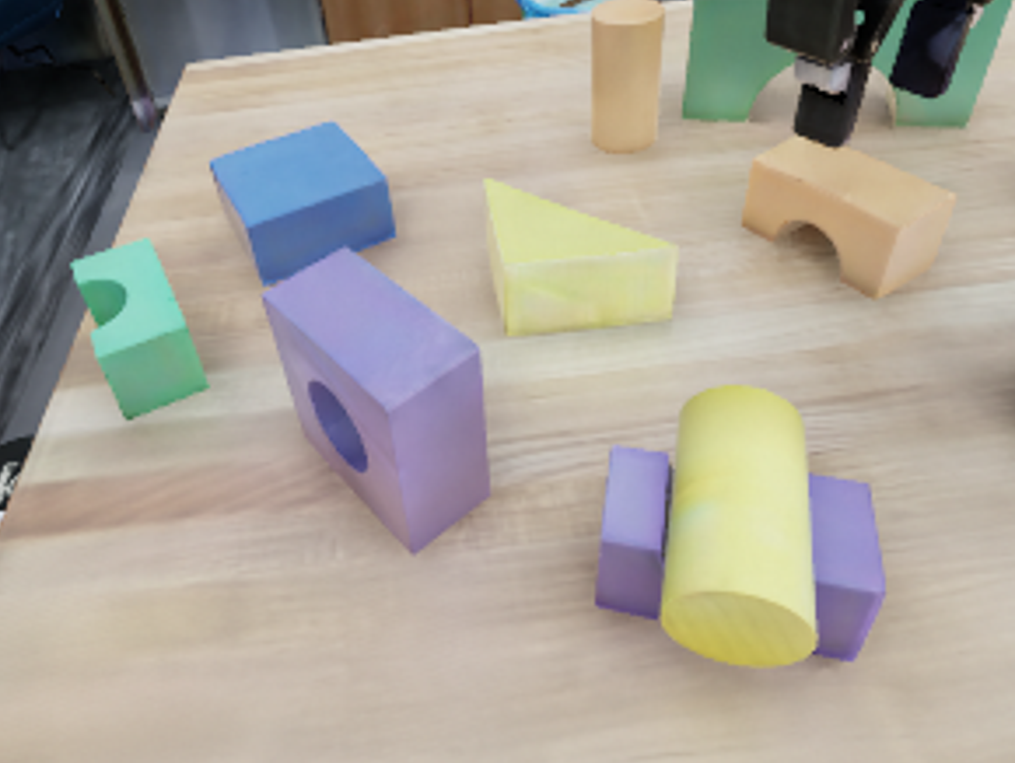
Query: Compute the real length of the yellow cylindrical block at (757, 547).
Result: 8.1 centimeters
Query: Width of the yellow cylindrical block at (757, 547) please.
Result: 3.8 centimeters
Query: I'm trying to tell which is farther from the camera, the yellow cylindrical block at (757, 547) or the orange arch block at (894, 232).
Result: the orange arch block
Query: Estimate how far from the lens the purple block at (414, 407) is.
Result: 24.3 centimeters
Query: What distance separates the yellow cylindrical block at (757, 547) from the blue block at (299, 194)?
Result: 26.9 centimeters
